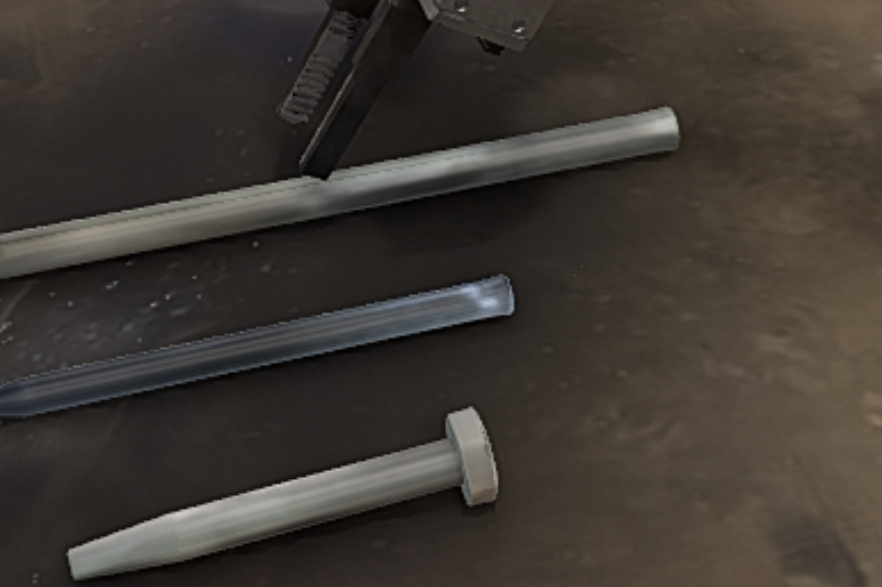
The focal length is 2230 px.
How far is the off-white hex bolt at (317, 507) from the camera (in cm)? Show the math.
True size ≈ 13.6 cm
Opposite edges: (130, 570), (490, 450)
Apparent size = √((490 − 130)² + (570 − 450)²) = 379 px
Depth = focal length × true size / apparent size = 2230 × 13.6 / 379 = 80.0 cm
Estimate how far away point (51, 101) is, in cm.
103.3
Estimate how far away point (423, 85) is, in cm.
103.3
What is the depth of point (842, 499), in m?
0.82
